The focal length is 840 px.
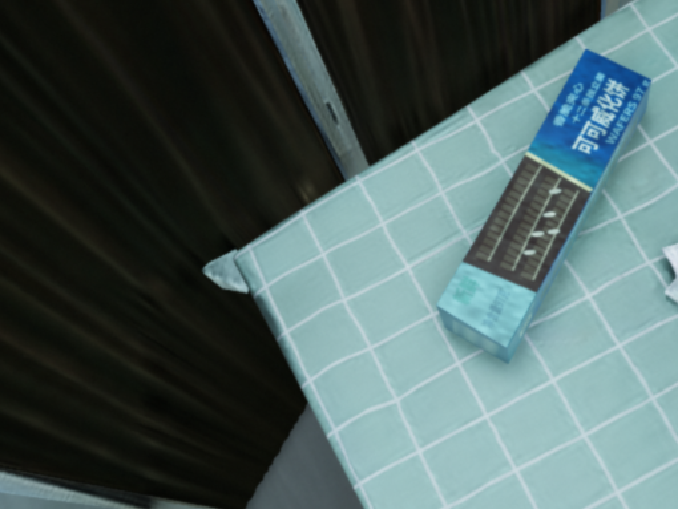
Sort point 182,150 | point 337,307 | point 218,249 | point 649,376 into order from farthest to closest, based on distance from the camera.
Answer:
point 218,249, point 182,150, point 337,307, point 649,376

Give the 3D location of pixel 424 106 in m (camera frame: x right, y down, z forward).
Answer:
(0.116, -0.198, 1.129)

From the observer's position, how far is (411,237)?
1.879 feet

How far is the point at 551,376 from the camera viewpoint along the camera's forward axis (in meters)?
0.512

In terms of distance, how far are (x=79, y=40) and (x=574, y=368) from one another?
16.86 inches

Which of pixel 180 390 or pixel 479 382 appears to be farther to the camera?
pixel 180 390

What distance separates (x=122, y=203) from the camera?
29.61 inches

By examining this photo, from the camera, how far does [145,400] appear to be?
91.1cm

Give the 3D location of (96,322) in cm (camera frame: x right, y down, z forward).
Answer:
(-22.3, 6.3, 78.7)

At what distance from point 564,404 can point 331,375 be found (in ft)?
0.492

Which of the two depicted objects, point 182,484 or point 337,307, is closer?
point 337,307

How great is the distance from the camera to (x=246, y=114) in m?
0.864

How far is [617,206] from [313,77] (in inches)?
18.34

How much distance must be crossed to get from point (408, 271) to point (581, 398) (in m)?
0.141

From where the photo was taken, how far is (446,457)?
508mm

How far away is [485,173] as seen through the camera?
1.897ft

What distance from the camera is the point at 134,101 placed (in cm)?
71.7
